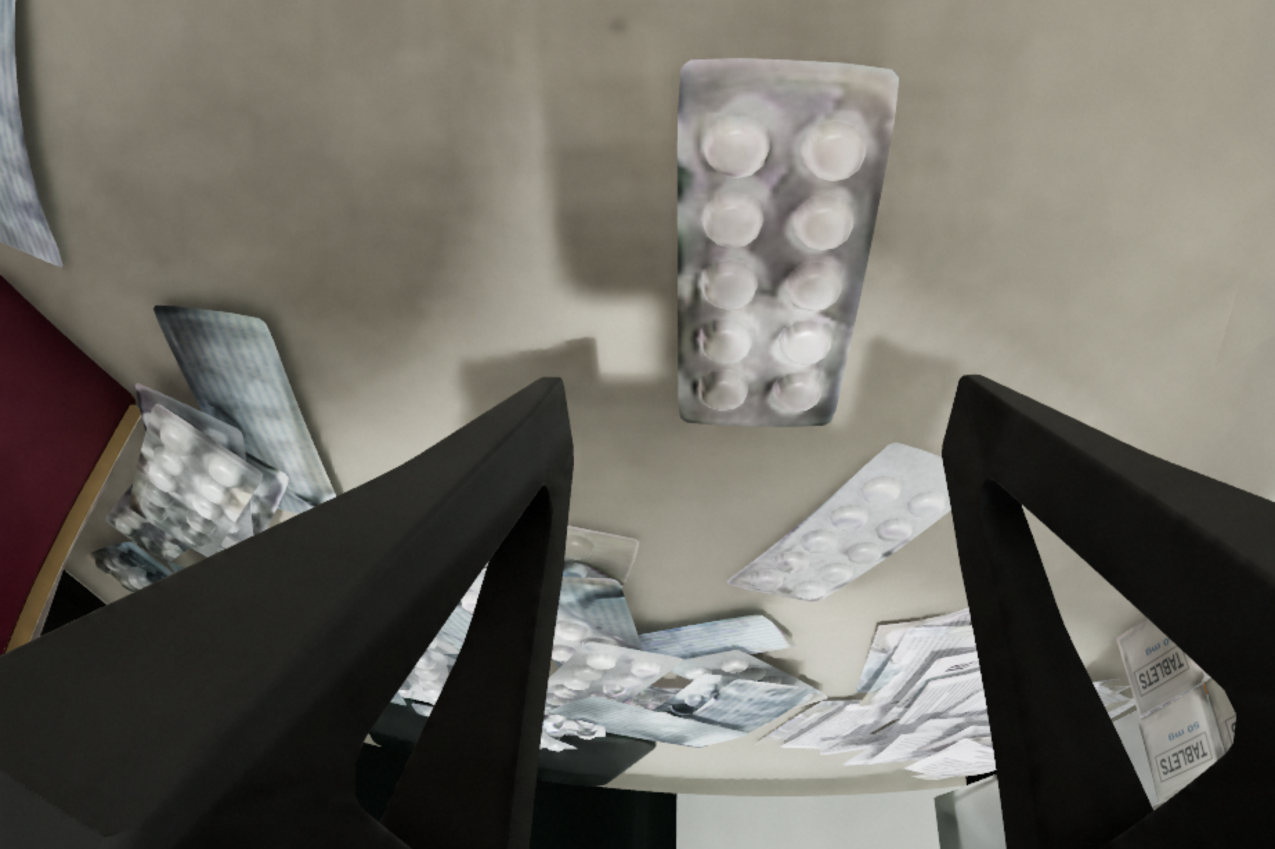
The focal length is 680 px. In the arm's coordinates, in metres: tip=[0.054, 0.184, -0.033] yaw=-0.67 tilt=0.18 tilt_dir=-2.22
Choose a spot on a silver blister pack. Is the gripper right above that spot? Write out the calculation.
Silver blister pack: pixel (779, 351)
Where the gripper would land: (750, 257)
Gap right in the picture ≈ 0.007 m
Gap up in the picture ≈ -0.022 m
Picture right, in the arm's axes = (cos(yaw), sin(yaw)) = (cos(-0.67), sin(-0.67)) = (0.784, -0.621)
Picture up, in the arm's axes = (-sin(yaw), cos(yaw)) = (0.621, 0.784)
Move = gap right * picture right + gap up * picture up = 0.007 * (0.784, -0.621) + (-0.022) * (0.621, 0.784) = (-0.008, -0.022) m
Goal = tip + move = (0.054, 0.184) + (-0.008, -0.022) = (0.046, 0.162) m
Distance to move = sqrt((-0.008)^2 + (-0.022)^2) = 0.023 m
Lined up (within 0.02 m)? 0.023 >= 0.02, so no
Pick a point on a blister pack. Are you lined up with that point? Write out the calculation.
Blister pack: pixel (192, 477)
Where the gripper would land: (750, 257)
Gap right in the picture ≈ -0.147 m
Gap up in the picture ≈ -0.059 m
Picture right, in the arm's axes = (cos(yaw), sin(yaw)) = (cos(-0.67), sin(-0.67)) = (0.784, -0.621)
Picture up, in the arm's axes = (-sin(yaw), cos(yaw)) = (0.621, 0.784)
Move = gap right * picture right + gap up * picture up = -0.147 * (0.784, -0.621) + (-0.059) * (0.621, 0.784) = (-0.152, 0.045) m
Goal = tip + move = (0.054, 0.184) + (-0.152, 0.045) = (-0.098, 0.229) m
Distance to move = sqrt((-0.152)^2 + 0.045^2) = 0.159 m
Lined up (within 0.02 m)? 0.159 >= 0.02, so no
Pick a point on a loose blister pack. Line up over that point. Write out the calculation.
Loose blister pack: pixel (885, 506)
Where the gripper would land: (750, 257)
Gap right in the picture ≈ 0.039 m
Gap up in the picture ≈ -0.079 m
Picture right, in the arm's axes = (cos(yaw), sin(yaw)) = (cos(-0.67), sin(-0.67)) = (0.784, -0.621)
Picture up, in the arm's axes = (-sin(yaw), cos(yaw)) = (0.621, 0.784)
Move = gap right * picture right + gap up * picture up = 0.039 * (0.784, -0.621) + (-0.079) * (0.621, 0.784) = (-0.018, -0.086) m
Goal = tip + move = (0.054, 0.184) + (-0.018, -0.086) = (0.036, 0.098) m
Distance to move = sqrt((-0.018)^2 + (-0.086)^2) = 0.088 m
Lined up before the move (within 0.02 m)? 0.088 >= 0.02, so no
